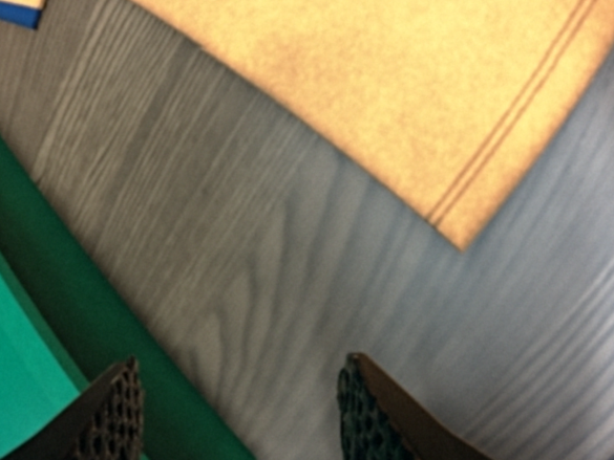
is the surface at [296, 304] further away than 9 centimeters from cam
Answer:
yes
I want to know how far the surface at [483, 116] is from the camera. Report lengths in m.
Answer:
0.167
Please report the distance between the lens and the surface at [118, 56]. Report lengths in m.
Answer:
0.235
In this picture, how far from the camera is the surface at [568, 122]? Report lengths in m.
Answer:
0.160
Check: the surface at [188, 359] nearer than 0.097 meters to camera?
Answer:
no
